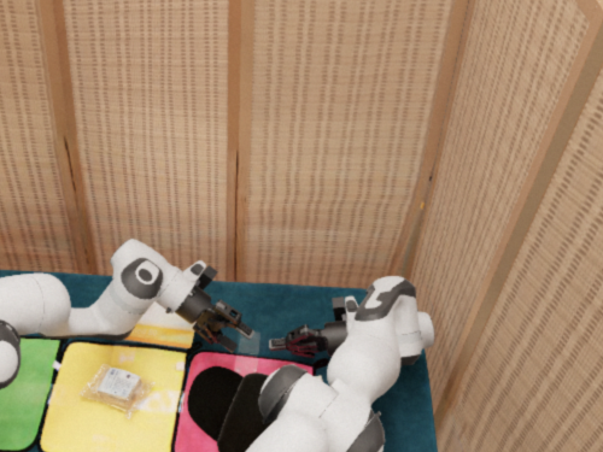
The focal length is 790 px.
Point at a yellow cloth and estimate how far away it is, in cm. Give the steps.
Location: (71, 427)
Edge pixels: (47, 394), (174, 419)
Size in pixels = sqrt((174 - 47)^2 + (419 - 394)^2) = 129 px
Real size ≈ 29.3 cm
Distance from the camera = focal length * real size / size in pixels = 790 * 29.3 / 129 = 179.4 cm
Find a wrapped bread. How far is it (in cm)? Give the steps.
Location: (103, 386)
Edge pixels: (92, 376), (142, 401)
Size in pixels = sqrt((142 - 92)^2 + (401 - 376)^2) = 56 px
Real size ≈ 12.7 cm
Distance from the camera = focal length * real size / size in pixels = 790 * 12.7 / 56 = 179.2 cm
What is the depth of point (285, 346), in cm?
174.0
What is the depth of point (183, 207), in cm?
205.7
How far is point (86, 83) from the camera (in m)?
1.93
